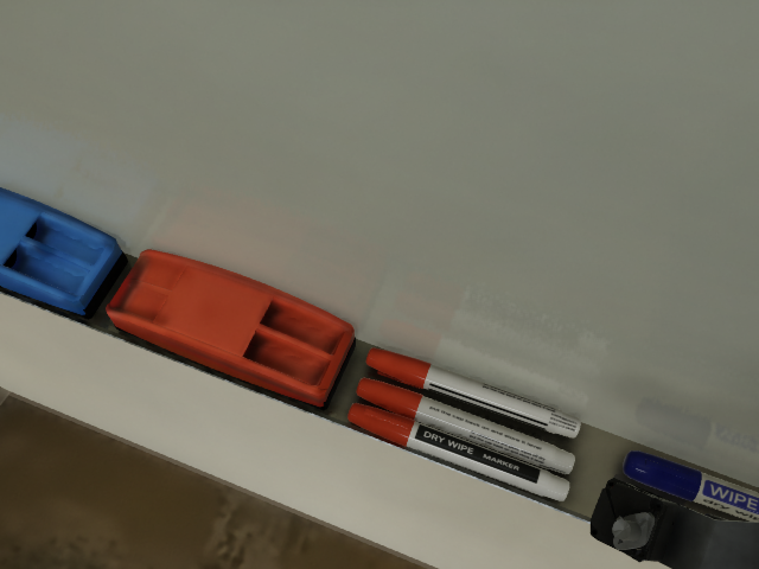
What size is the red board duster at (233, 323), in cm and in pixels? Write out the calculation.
True size: about 15.3 cm
Edge pixels: (124, 280), (344, 368)
Size in the image = sqrt((344 - 124)^2 + (368 - 280)^2) = 237 px
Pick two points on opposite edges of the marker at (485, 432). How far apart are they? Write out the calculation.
True size: about 9.7 cm
Edge pixels: (418, 407), (572, 465)
Size in the image = sqrt((572 - 418)^2 + (465 - 407)^2) = 165 px
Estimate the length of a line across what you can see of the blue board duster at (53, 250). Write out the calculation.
True size: about 5.9 cm
Edge pixels: (34, 298), (68, 214)
Size in the image = sqrt((68 - 34)^2 + (298 - 214)^2) = 91 px
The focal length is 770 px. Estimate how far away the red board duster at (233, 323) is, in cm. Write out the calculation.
Distance from the camera = focal length * true size / size in the image = 770 * 15.3 / 237 = 49.7 cm
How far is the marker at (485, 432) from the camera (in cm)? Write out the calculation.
Distance from the camera = focal length * true size / size in the image = 770 * 9.7 / 165 = 45.3 cm
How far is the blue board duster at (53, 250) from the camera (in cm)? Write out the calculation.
Distance from the camera = focal length * true size / size in the image = 770 * 5.9 / 91 = 49.9 cm
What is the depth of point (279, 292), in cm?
48.4
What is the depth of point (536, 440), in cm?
46.3
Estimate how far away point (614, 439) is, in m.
0.479
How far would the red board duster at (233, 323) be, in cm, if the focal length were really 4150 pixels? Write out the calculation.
Distance from the camera = focal length * true size / size in the image = 4150 * 15.3 / 237 = 267.9 cm
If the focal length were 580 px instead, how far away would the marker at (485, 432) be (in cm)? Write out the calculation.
Distance from the camera = focal length * true size / size in the image = 580 * 9.7 / 165 = 34.1 cm
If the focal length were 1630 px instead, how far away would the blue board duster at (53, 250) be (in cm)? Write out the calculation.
Distance from the camera = focal length * true size / size in the image = 1630 * 5.9 / 91 = 105.7 cm
